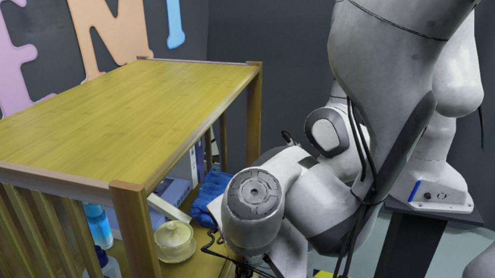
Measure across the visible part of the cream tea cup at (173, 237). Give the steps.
Actual span ≈ 8.9 cm
Endpoints: (160, 248), (190, 225)
Apparent span = √((190 - 160)² + (248 - 225)²) = 38 px
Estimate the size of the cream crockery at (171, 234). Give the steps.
Actual span ≈ 7.9 cm
Endpoints: (157, 234), (190, 234)
Apparent span = 190 - 157 = 33 px
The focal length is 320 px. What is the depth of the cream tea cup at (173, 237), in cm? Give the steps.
Distance = focal length · actual span / apparent span = 320 · 8.9 / 38 = 74.9 cm
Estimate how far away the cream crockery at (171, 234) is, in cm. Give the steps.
Distance = focal length · actual span / apparent span = 320 · 7.9 / 33 = 76.6 cm
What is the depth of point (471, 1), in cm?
27.5
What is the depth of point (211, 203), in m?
0.558
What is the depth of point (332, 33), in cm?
34.1
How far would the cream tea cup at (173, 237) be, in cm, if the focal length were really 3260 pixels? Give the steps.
Distance = focal length · actual span / apparent span = 3260 · 8.9 / 38 = 763.5 cm
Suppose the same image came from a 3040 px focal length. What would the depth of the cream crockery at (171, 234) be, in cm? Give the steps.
Distance = focal length · actual span / apparent span = 3040 · 7.9 / 33 = 727.8 cm
